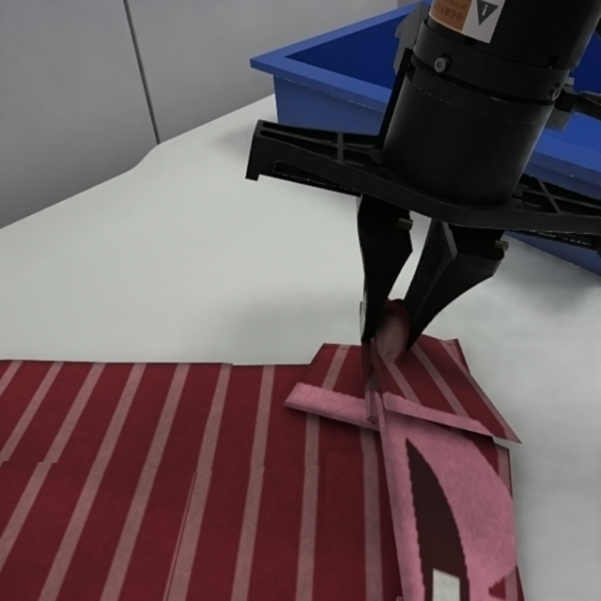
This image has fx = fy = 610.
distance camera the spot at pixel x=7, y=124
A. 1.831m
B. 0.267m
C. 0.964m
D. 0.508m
D

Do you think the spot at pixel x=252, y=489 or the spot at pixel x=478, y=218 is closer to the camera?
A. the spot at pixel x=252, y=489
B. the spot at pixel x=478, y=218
B

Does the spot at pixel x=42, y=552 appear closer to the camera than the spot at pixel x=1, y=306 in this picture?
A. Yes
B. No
A

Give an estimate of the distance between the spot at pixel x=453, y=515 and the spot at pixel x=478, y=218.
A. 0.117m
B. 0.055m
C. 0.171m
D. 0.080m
A

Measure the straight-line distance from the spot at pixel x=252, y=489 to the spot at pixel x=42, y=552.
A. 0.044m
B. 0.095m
B

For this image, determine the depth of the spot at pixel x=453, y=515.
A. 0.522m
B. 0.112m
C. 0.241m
C

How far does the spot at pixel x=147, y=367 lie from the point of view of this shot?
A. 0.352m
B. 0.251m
A

